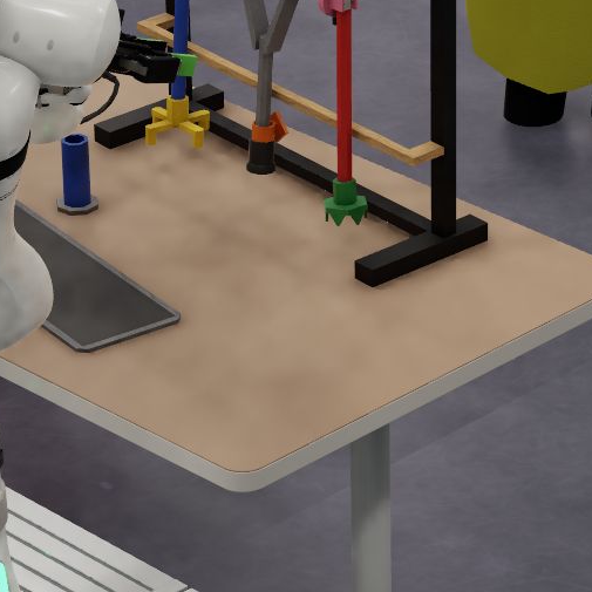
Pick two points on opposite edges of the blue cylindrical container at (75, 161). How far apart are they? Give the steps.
Actual span ≈ 9.2 cm
Edges: (77, 133), (77, 215)
Span in pixels = 215 − 133 = 82 px
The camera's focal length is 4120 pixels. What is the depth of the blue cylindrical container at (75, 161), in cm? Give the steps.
Depth = focal length × actual span ÷ span in pixels = 4120 × 9.2 ÷ 82 = 462.2 cm
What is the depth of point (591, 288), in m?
4.49
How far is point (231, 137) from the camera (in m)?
4.78
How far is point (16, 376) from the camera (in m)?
4.33
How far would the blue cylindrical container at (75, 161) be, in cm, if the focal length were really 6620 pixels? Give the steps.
Depth = focal length × actual span ÷ span in pixels = 6620 × 9.2 ÷ 82 = 742.7 cm
